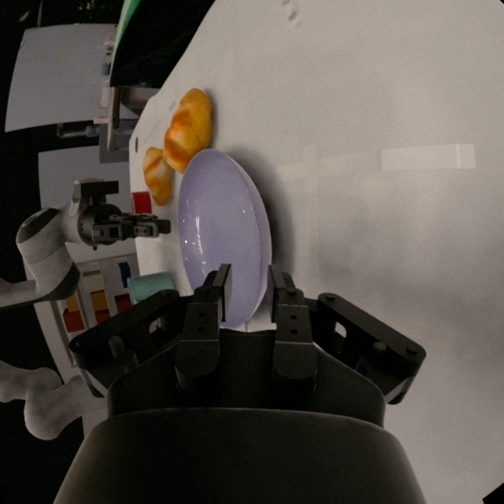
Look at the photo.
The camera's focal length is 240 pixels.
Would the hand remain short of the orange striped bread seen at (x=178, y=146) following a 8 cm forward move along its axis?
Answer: yes
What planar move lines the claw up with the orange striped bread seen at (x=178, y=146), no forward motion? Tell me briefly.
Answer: Jog 8.7 cm left and 10.6 cm up.
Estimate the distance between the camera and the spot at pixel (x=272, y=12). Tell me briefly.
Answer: Approximately 15.3 cm.
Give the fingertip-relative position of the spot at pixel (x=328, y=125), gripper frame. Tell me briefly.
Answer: 5.4 cm right, 10.4 cm up and 2.4 cm forward, gripper frame.
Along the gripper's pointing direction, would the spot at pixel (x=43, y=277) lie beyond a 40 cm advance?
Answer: no
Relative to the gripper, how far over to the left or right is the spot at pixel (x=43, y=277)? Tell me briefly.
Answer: 39.6 cm left.
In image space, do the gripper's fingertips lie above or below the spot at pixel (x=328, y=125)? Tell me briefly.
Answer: The gripper's fingertips appear below the spot at pixel (x=328, y=125) in the image.
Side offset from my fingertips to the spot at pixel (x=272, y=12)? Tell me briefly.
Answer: Around 2.1 cm right.
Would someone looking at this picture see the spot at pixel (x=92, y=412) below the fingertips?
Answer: Yes.
